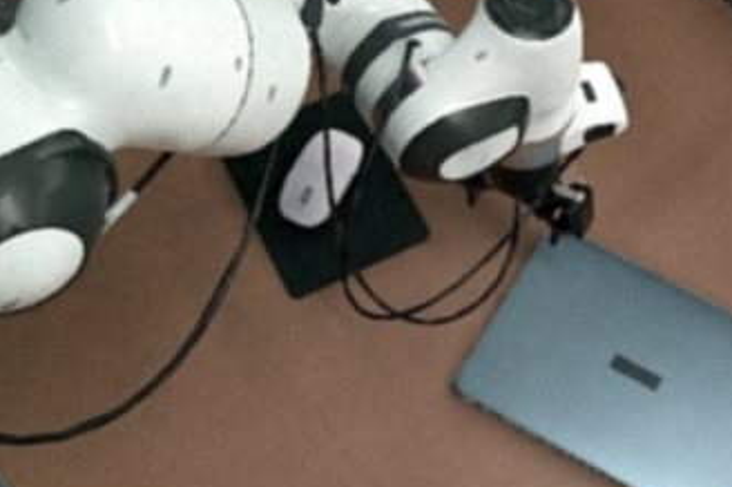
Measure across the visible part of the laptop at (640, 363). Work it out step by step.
Physical size ≈ 21.3 cm
Endpoints: (587, 466), (682, 286)
Size in the image = √((682 - 587)² + (466 - 286)²) = 204 px
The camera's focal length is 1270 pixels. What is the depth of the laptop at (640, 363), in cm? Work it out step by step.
Depth = focal length · physical size / size in the image = 1270 · 21.3 / 204 = 132.6 cm
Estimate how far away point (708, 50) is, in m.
1.405
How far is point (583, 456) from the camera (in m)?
1.222
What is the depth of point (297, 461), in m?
1.245
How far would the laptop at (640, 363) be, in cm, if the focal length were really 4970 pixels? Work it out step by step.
Depth = focal length · physical size / size in the image = 4970 · 21.3 / 204 = 518.9 cm
